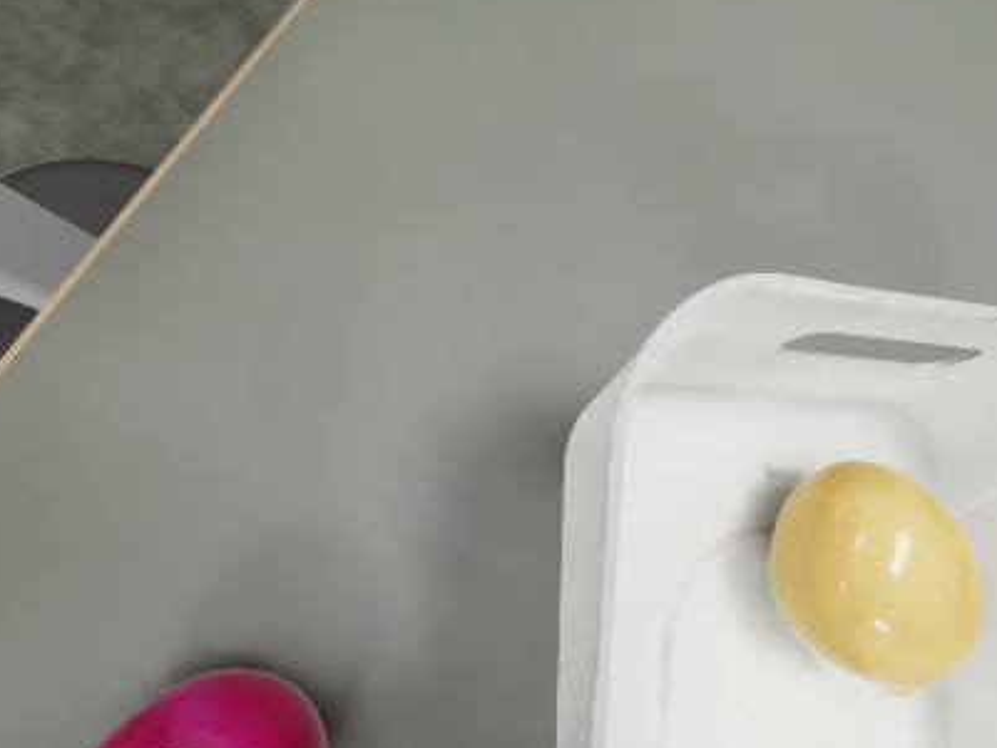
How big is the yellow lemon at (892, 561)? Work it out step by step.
True size ≈ 6.6 cm
Edges: (808, 647), (945, 509)
Size in the image = √((945 - 808)² + (647 - 509)²) = 194 px
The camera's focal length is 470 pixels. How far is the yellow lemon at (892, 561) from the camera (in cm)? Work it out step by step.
Distance = focal length × true size / size in the image = 470 × 6.6 / 194 = 16.0 cm
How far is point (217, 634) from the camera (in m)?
0.204
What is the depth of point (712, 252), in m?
0.260
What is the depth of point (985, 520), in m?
0.200
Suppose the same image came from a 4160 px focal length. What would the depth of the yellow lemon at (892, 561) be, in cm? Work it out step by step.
Distance = focal length × true size / size in the image = 4160 × 6.6 / 194 = 141.5 cm
